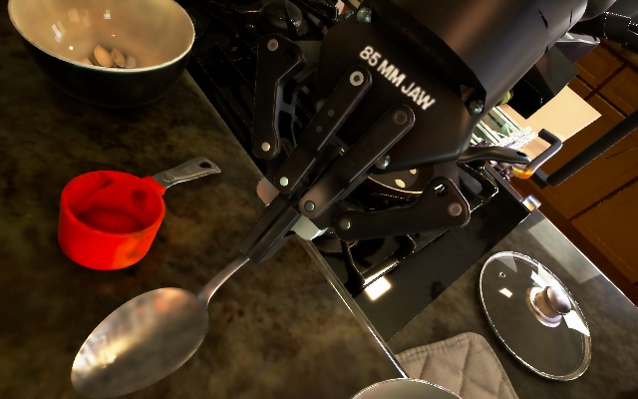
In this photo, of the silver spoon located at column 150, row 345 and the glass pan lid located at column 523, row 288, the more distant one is the glass pan lid.
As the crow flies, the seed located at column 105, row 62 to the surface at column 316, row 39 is 0.498 m.
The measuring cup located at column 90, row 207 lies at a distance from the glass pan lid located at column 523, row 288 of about 0.560 m.
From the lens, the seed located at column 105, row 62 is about 0.300 m away.
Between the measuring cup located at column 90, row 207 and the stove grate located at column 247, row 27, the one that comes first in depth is the measuring cup.
